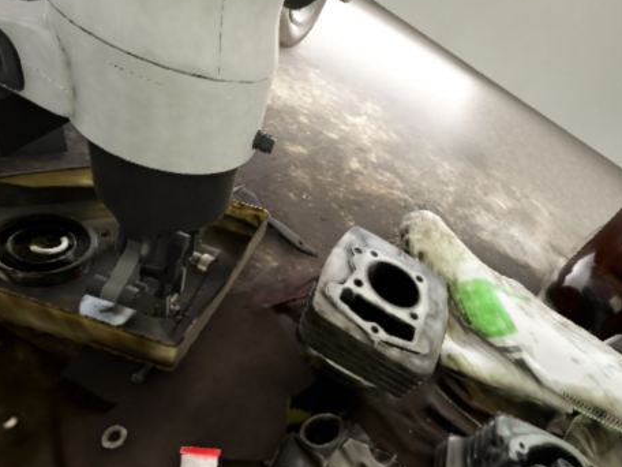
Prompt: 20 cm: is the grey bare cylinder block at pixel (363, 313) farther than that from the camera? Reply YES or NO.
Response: YES

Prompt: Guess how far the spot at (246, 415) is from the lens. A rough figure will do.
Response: 27 cm

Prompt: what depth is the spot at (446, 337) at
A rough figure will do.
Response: 39 cm

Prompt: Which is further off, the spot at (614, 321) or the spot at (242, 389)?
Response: The spot at (614, 321)

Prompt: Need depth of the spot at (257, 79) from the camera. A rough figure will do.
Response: 15 cm

